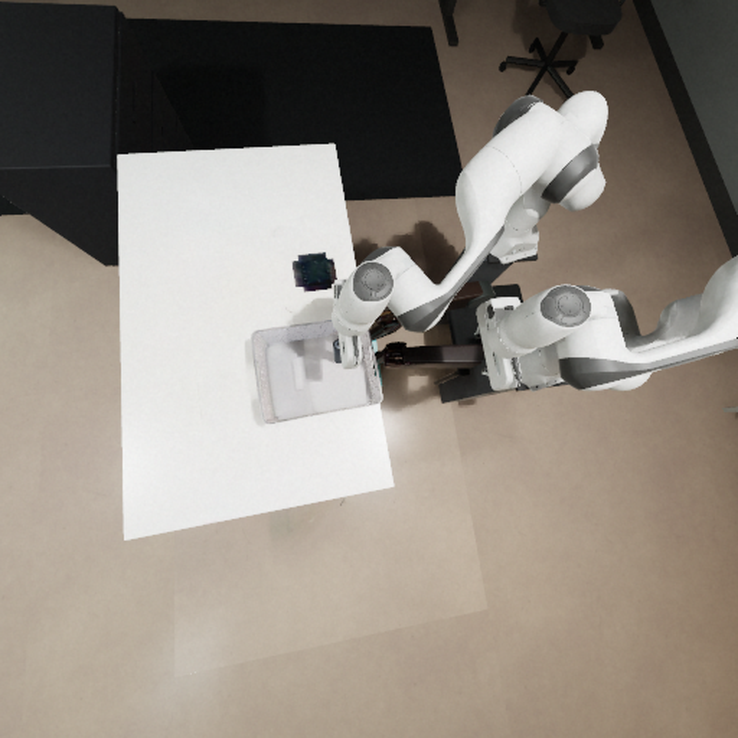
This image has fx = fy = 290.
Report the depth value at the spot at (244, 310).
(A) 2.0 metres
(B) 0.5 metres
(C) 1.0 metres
C
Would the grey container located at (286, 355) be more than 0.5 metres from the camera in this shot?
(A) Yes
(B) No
A
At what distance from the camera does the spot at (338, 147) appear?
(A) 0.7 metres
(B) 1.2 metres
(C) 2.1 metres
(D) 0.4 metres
C
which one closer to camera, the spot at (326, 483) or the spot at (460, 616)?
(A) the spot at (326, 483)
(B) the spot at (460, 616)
A
